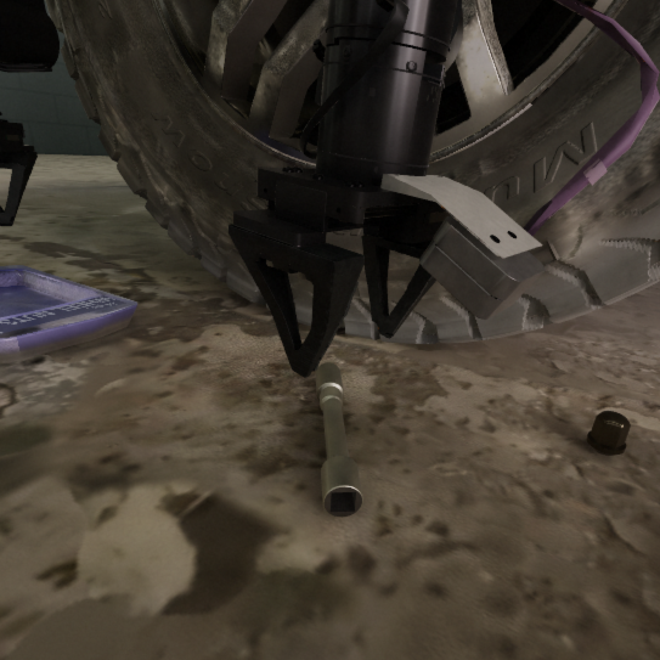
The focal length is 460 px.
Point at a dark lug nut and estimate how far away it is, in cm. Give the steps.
Pixel: (610, 435)
Opposite edges: (602, 454), (616, 412)
Size in pixels = √((616 − 602)² + (454 − 412)²) = 44 px
Real size ≈ 3.0 cm
Distance = focal length × real size / size in pixels = 460 × 3.0 / 44 = 31.4 cm
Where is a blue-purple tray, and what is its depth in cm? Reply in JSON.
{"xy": [62, 319], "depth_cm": 40.9}
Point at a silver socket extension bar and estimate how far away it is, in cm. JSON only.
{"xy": [345, 469], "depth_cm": 24.9}
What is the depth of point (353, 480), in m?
0.24
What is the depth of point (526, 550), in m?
0.23
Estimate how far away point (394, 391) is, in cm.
38.0
